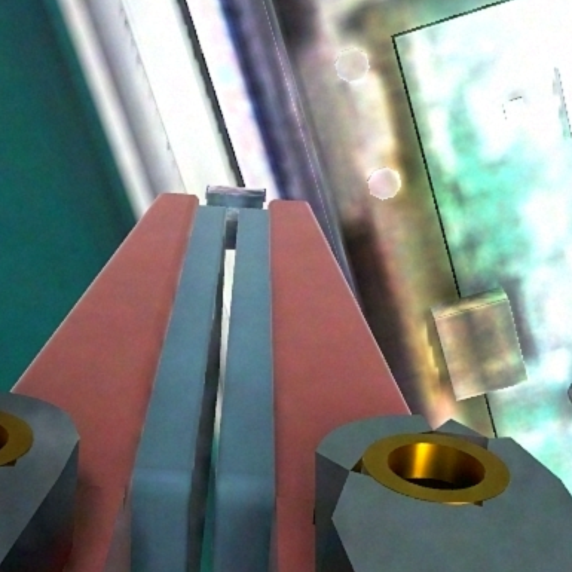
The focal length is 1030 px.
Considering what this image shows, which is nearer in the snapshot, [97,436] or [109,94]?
[97,436]

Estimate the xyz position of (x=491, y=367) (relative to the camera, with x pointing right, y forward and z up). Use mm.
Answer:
(33, 167, -13)

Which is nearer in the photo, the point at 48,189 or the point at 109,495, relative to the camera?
the point at 109,495

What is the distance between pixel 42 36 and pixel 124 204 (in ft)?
0.090

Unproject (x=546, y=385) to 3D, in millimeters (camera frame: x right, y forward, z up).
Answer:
(44, 175, -17)

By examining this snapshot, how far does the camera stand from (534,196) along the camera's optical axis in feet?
0.538

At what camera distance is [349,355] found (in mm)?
67

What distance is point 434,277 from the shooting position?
0.169 meters

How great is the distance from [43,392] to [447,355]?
0.380 ft

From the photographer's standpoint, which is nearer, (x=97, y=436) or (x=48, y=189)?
(x=97, y=436)

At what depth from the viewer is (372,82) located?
159mm

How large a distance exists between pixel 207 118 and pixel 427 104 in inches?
1.34

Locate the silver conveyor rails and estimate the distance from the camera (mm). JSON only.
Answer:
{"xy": [183, 112], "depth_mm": 152}

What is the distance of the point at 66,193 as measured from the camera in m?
0.160

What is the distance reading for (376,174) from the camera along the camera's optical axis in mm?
163

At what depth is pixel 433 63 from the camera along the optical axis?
0.517ft

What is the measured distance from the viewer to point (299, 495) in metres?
0.049
